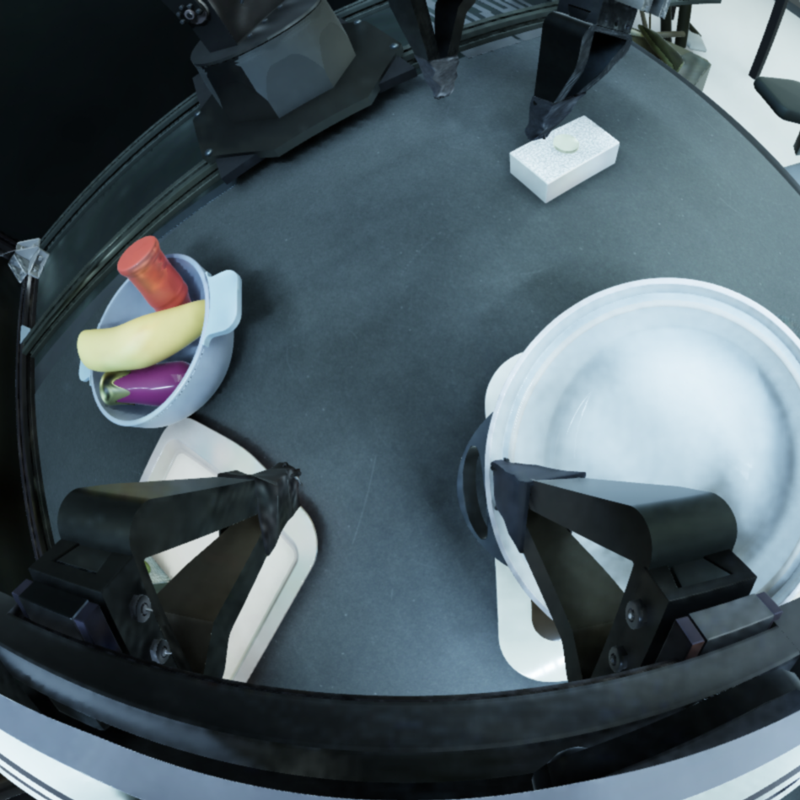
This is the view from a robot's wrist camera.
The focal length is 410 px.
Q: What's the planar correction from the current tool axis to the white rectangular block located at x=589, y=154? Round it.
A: 12 centimeters right; 15 centimeters up
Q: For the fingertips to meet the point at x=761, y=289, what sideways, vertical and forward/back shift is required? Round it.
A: 23 centimeters right; 8 centimeters up; 9 centimeters forward
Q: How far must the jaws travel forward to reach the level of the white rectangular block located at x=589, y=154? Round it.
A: about 13 centimeters
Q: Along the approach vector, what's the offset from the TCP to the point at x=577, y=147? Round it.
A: about 13 centimeters
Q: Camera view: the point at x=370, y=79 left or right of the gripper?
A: left
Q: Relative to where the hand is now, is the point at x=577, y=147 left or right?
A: right
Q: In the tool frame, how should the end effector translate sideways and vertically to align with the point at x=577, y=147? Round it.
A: 11 centimeters right; 15 centimeters up
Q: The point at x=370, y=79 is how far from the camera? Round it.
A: about 26 centimeters
